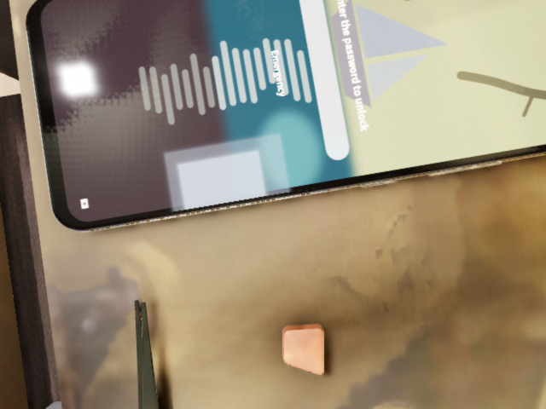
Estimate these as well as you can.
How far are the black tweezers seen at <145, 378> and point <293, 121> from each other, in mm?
Roughly 89 mm.

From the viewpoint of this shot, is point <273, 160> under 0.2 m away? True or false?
True

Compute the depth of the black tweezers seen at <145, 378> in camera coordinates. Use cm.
I'd estimate 12.0 cm.

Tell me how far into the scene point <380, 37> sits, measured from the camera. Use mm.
Roughly 120 mm from the viewpoint.

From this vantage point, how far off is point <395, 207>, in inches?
The camera is 5.0 in from point <395, 207>.

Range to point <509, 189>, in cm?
Close to 12.7 cm.

